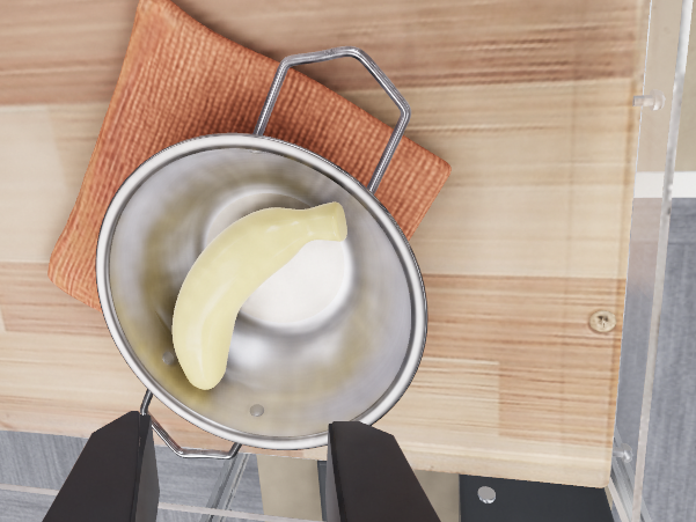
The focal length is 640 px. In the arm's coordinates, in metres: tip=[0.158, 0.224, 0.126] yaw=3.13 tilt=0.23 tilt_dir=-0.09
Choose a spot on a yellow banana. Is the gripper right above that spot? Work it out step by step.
Yellow banana: pixel (236, 254)
Spot straight below the gripper: (313, 280)
Gap right in the image: about -0.019 m
Gap up in the image: about 0.017 m
Image right, in the arm's axes = (cos(yaw), sin(yaw)) = (cos(3.13), sin(3.13)) = (-1.000, 0.012)
Image up, in the arm's axes = (-sin(yaw), cos(yaw)) = (-0.012, -1.000)
Move = gap right * image right + gap up * image up = -0.019 * (-1.000, 0.012) + 0.017 * (-0.012, -1.000) = (0.019, -0.017) m
New position = tip + move = (0.158, 0.224) + (0.019, -0.017) = (0.177, 0.207) m
Distance to move = sqrt(0.019^2 + (-0.017)^2) = 0.025 m
Lined up (within 0.02 m)? 0.025 >= 0.02, so no
